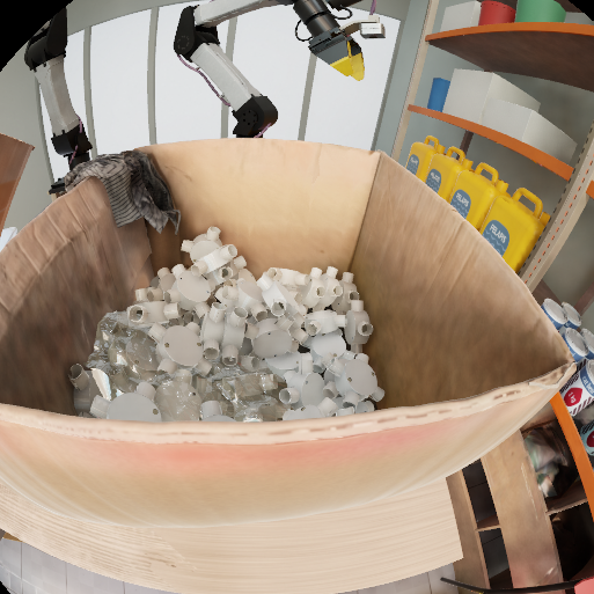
Input: How far away from the viewer does the can located at (589, 383) sit? I need it in centimetres. Leave out the unit.
Output: 36.0
Input: what is distance of the grey cloth rag located at (146, 199) to the camera
I need it in centimetres. Leave out the unit.
Output: 38.0
Input: What's the depth to the junction box located at (182, 346)? I need it in centimetres. Leave out the unit.
Output: 35.1
Input: From where this photo was taken, how far away is the spot at pixel (390, 403)? I need it in centimetres. Leave out the unit.
Output: 38.7
Input: So how far is the grey cloth rag located at (146, 199) from the can located at (589, 383)? I need it in centimetres. Leave out the unit.
Output: 94.6
Input: the spot at pixel (433, 416) further than 6cm from cam
True or false?
Output: true
